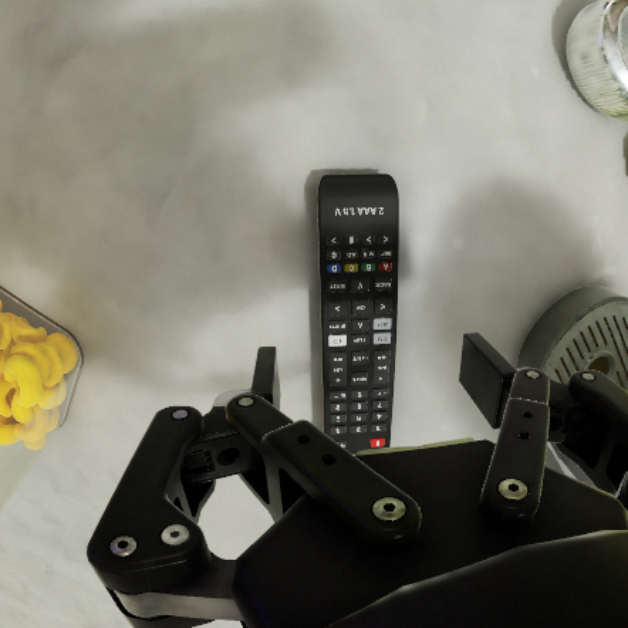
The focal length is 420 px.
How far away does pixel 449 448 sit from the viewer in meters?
0.094

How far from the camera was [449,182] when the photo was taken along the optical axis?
22.4cm

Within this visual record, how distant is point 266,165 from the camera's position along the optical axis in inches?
8.61

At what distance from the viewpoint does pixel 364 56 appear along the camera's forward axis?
0.200 metres

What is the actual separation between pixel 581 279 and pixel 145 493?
28.0 cm

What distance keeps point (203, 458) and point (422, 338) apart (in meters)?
0.176

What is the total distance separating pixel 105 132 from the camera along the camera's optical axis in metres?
0.208

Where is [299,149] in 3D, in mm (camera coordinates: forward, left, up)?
(216, 8, 89)

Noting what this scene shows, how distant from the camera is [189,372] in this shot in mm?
257

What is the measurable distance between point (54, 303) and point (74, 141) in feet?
0.344

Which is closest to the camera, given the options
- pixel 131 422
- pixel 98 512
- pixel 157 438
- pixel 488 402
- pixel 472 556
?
pixel 472 556

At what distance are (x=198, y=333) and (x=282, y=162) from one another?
112 millimetres

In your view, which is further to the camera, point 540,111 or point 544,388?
point 540,111

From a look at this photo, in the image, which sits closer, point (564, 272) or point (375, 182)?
point (375, 182)

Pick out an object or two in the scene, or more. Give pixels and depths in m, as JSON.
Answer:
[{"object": "black remote control", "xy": [347, 394], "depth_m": 0.239}]

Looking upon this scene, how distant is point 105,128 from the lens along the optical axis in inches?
8.15

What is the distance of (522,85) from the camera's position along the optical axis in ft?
0.672

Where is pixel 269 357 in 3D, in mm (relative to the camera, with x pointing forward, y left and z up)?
(149, 16, -15)
